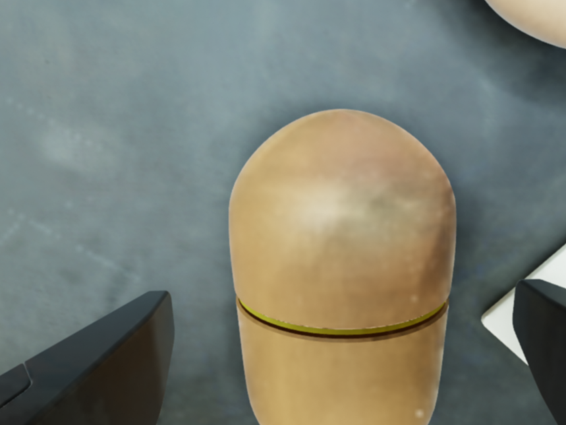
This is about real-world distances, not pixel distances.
Going straight from point <412, 185> to point <425, 330> covers 3 centimetres.
The distance between the camera and the toy kiwi @ <384, 208> comes out to 9 centimetres.
In camera coordinates, point <265, 420> has a depth of 11 centimetres.
Seen from the camera, of point <336, 74> and point <412, 185> the further one is point <336, 74>.
